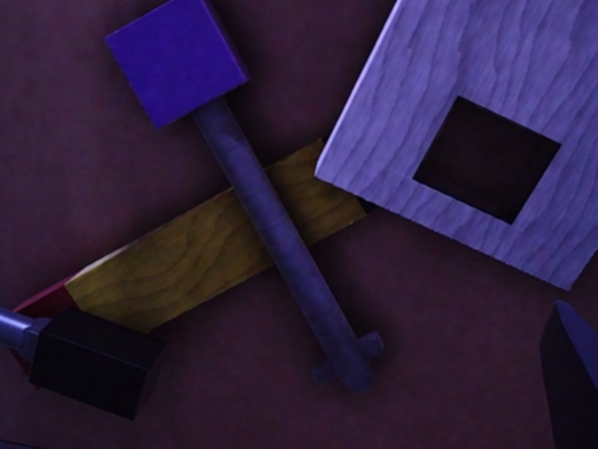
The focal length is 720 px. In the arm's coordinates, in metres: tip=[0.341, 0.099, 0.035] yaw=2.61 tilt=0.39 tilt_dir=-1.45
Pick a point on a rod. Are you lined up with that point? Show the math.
Rod: at (185, 71)
Going straight down, the gripper lands at: (358, 179)
Gap right in the image ≈ -0.051 m
Gap up in the image ≈ 0.020 m
Image right, in the arm's axes = (cos(yaw), sin(yaw)) = (cos(2.61), sin(2.61)) = (-0.862, 0.507)
Image up, in the arm's axes = (-sin(yaw), cos(yaw)) = (-0.507, -0.862)
Move = gap right × image right + gap up × image up = -0.051 × (-0.862, 0.507) + 0.020 × (-0.507, -0.862) = (0.034, -0.043) m
Target = tip + move = (0.341, 0.099) + (0.034, -0.043) = (0.375, 0.056) m
Length of the move = √(0.034² + (-0.043)²) = 0.055 m
Lined up (within 0.02 m)? 0.055 ≥ 0.02, so no
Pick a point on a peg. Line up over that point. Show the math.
Peg: at (64, 343)
Going straight down, the gripper lands at: (358, 179)
Gap right in the image ≈ -0.081 m
Gap up in the image ≈ -0.061 m
Image right, in the arm's axes = (cos(yaw), sin(yaw)) = (cos(2.61), sin(2.61)) = (-0.862, 0.507)
Image up, in the arm's axes = (-sin(yaw), cos(yaw)) = (-0.507, -0.862)
Move = gap right × image right + gap up × image up = -0.081 × (-0.862, 0.507) + (-0.061) × (-0.507, -0.862) = (0.101, 0.012) m
Target = tip + move = (0.341, 0.099) + (0.101, 0.012) = (0.442, 0.111) m
Length of the move = √(0.101² + 0.012²) = 0.102 m
Lined up before the move (within 0.02 m)? 0.102 ≥ 0.02, so no
